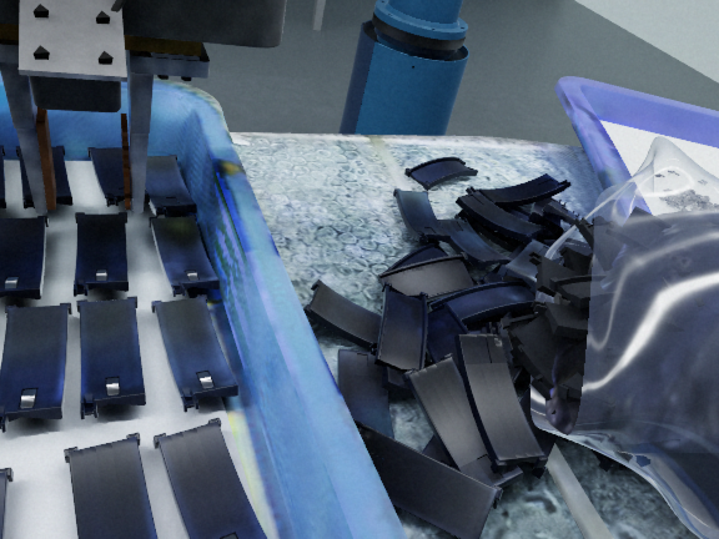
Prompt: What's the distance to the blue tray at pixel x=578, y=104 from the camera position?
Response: 47 centimetres.

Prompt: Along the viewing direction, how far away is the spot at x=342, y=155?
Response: 40 centimetres.

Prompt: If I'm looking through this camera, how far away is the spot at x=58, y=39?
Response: 17 centimetres.

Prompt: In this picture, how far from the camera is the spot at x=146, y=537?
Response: 17 centimetres.

